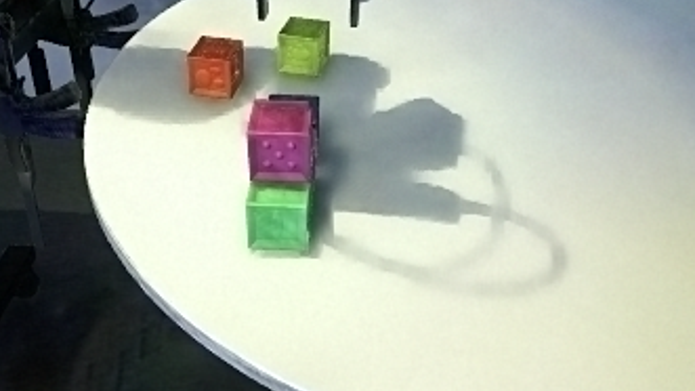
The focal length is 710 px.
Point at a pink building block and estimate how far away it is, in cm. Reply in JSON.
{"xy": [286, 156], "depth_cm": 62.0}
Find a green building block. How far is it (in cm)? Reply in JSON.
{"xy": [282, 204], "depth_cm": 60.6}
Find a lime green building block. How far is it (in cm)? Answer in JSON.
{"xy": [309, 49], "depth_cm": 88.4}
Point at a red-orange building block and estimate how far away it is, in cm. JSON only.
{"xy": [221, 57], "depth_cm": 83.5}
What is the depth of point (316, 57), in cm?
88.3
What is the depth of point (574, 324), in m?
0.56
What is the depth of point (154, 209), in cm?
68.3
